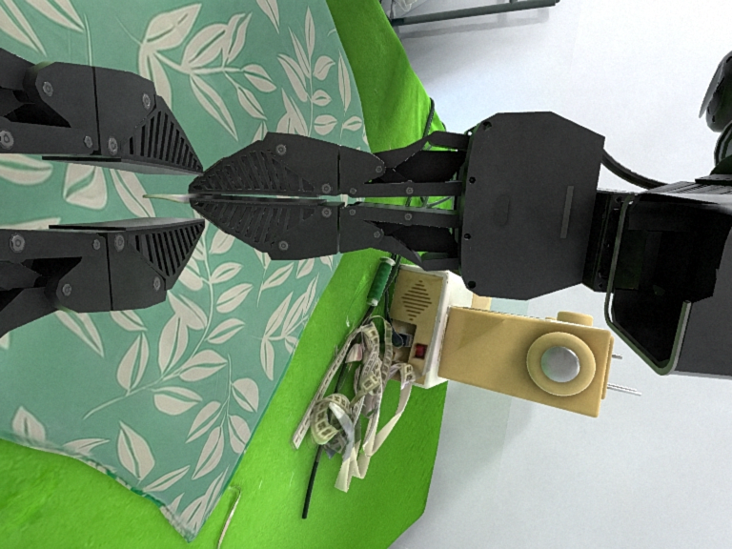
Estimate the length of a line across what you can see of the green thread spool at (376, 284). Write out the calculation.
Physical size ≈ 6.8 cm
Endpoints: (369, 304), (388, 257)
Size in the image = sqrt((388 - 369)^2 + (304 - 257)^2) = 51 px
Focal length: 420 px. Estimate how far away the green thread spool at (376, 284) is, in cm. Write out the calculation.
Distance from the camera = focal length * physical size / size in the image = 420 * 6.8 / 51 = 56.0 cm
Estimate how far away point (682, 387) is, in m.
0.888
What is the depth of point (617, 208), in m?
0.169
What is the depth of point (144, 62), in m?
0.237
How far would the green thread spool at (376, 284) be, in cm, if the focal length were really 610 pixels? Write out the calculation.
Distance from the camera = focal length * physical size / size in the image = 610 * 6.8 / 51 = 81.3 cm
